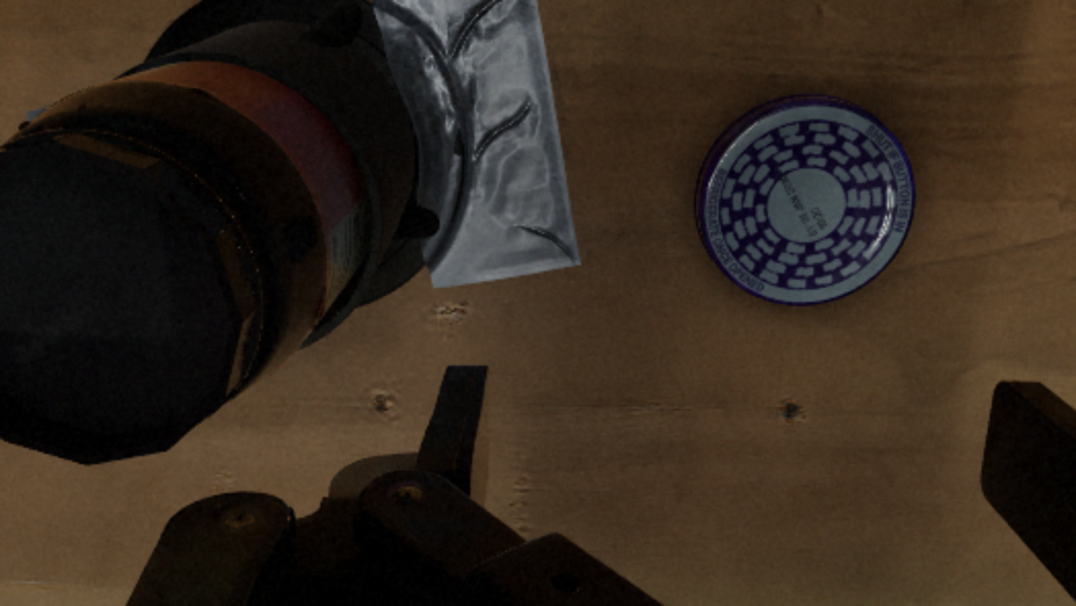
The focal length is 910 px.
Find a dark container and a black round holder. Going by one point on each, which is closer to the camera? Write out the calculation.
Dark container: at (144, 286), depth ≈ 16.4 cm
Black round holder: at (366, 103), depth ≈ 23.9 cm
Comparison: 16.4 < 23.9
Answer: dark container
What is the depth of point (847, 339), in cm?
29.8
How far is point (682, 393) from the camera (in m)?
0.306
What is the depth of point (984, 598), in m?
0.324
